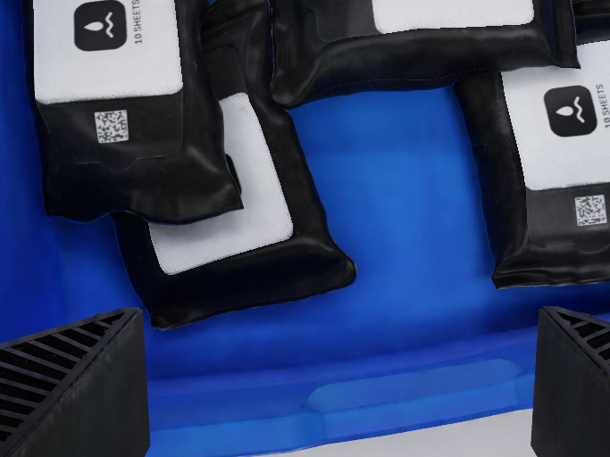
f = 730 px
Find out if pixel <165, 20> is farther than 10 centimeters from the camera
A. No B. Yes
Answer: B
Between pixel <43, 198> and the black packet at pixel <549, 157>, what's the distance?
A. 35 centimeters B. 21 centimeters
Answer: B
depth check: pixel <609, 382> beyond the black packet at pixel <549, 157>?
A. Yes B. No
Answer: B
